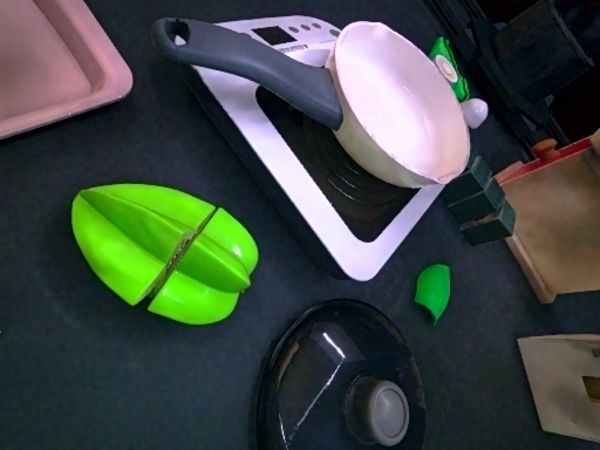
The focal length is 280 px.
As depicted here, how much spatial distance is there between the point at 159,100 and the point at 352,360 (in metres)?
0.186

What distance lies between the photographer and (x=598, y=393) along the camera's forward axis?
0.225 m

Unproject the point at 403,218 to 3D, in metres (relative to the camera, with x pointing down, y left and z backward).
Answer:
(-0.004, -0.070, -0.189)

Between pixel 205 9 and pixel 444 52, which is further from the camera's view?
pixel 444 52

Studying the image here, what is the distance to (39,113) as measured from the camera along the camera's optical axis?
12.1cm

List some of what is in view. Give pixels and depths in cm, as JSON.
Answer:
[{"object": "green toy food", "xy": [137, 225], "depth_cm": 10.3}, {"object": "white pan", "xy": [429, 135], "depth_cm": 22.1}, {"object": "dark green block", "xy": [462, 185], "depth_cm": 26.6}]

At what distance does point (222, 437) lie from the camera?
12.7 cm

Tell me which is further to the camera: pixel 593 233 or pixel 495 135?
pixel 495 135

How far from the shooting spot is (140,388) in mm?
118

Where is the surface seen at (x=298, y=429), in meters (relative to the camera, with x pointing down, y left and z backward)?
(0.095, 0.001, -0.131)

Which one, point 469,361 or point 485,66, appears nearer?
point 469,361

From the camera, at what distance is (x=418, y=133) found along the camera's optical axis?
8.69 inches

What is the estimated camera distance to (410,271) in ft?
0.744

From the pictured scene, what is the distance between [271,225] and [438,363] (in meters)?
0.163

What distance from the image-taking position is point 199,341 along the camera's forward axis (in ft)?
0.443

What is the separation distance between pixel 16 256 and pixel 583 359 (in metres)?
0.372

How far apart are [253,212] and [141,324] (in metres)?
0.082

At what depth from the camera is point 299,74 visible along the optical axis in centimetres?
13.5
